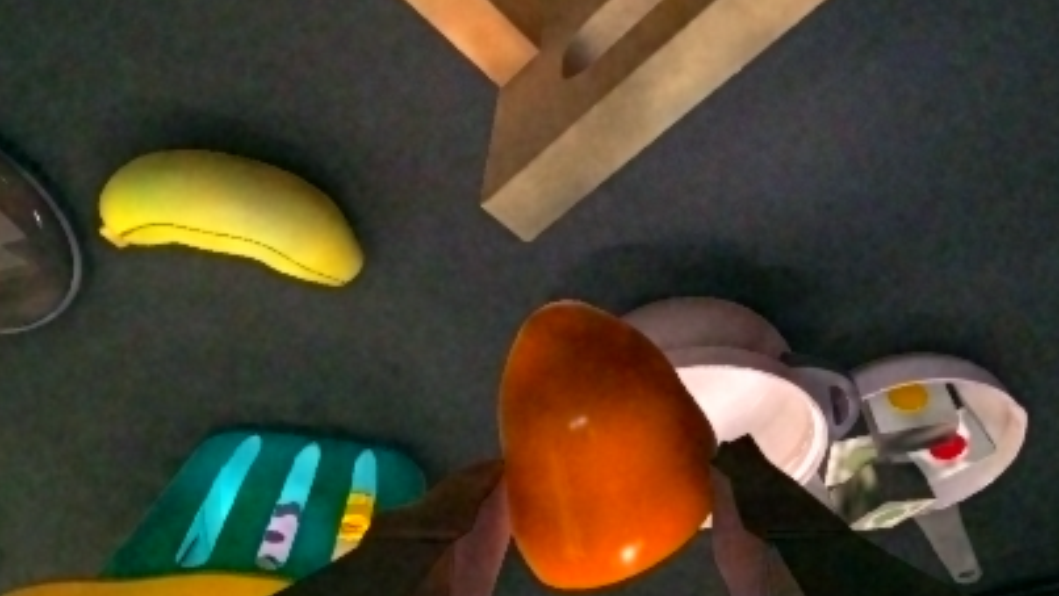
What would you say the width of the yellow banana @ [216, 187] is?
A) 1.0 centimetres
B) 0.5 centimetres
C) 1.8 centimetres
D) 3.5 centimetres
D)
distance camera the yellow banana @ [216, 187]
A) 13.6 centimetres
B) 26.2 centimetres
B)
